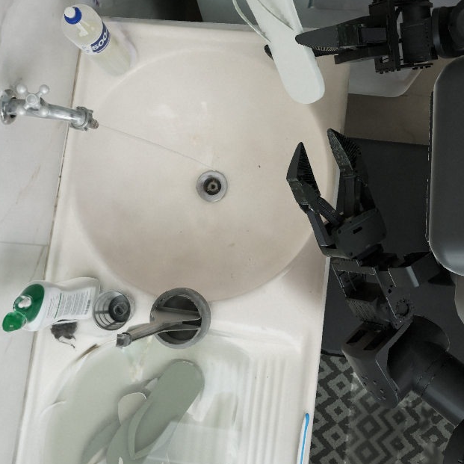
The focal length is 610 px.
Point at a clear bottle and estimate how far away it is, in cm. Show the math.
Pixel: (100, 49)
Edge pixels: (84, 53), (108, 28)
Size in the image = sqrt((108 - 84)^2 + (53 - 28)^2) = 35 px
True size ≈ 5.6 cm
Depth = focal length * true size / size in the image = 610 * 5.6 / 35 = 97.6 cm
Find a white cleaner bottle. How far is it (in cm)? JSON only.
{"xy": [81, 294], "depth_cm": 96.9}
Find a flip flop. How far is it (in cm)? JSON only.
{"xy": [270, 1], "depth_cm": 77.6}
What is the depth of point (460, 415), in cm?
79.2
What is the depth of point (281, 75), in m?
0.842
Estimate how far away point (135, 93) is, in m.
1.151
